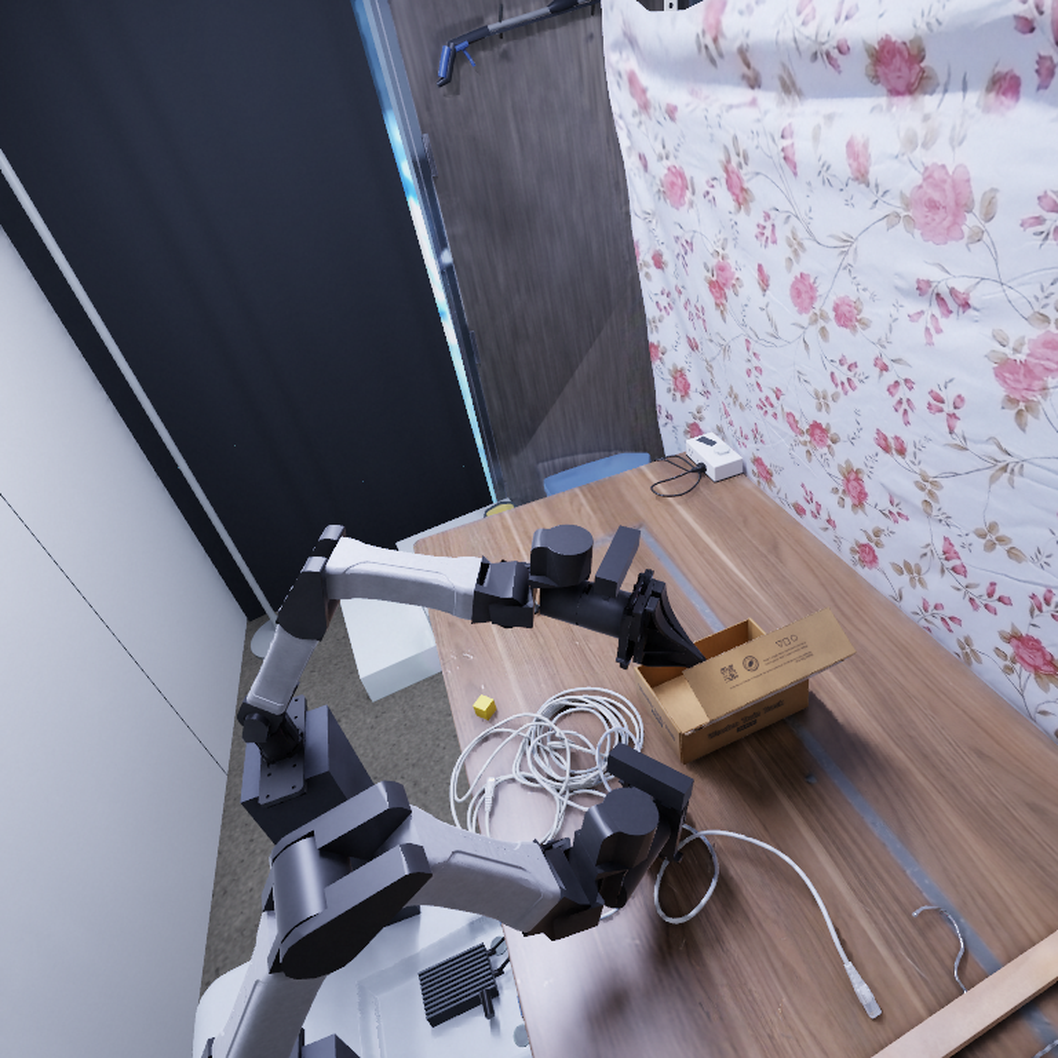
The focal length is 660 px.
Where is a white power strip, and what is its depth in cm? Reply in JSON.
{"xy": [722, 462], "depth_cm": 142.0}
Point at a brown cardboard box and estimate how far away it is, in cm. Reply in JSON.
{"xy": [740, 678], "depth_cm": 76.8}
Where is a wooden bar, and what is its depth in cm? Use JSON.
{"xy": [966, 1022], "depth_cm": 62.8}
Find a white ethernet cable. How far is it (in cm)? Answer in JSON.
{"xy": [548, 712], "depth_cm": 102.3}
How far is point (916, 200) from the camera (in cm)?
74.9
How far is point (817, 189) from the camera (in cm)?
88.4
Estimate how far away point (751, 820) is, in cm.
83.6
